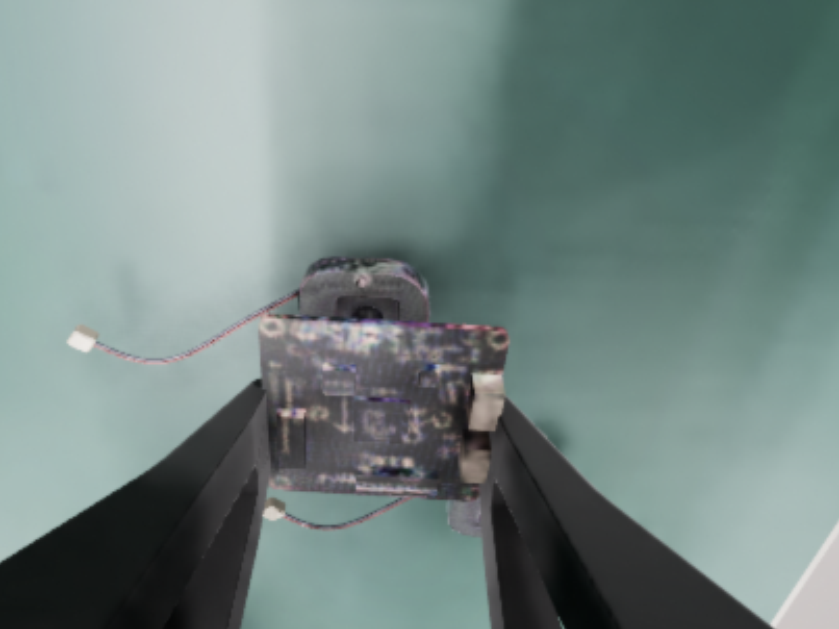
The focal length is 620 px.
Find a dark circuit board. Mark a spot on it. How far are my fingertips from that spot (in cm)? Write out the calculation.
Where the fingertips would meet: at (378, 413), depth ≈ 11.0 cm
Dark circuit board: at (434, 444), depth ≈ 10.6 cm
Forward = object depth - fingertip depth = 10.6 - 11.0 = -0.4 cm
Right of the fingertips ≈ 0.9 cm
Down from the fingertips ≈ 0.4 cm
Distance = sqrt(forward^2 + right^2 + down^2) = sqrt((-0.4)^2 + 0.9^2 + 0.4^2) = 1.1 cm
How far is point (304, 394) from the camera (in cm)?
10.1
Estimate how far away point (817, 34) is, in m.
0.106
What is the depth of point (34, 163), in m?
0.123
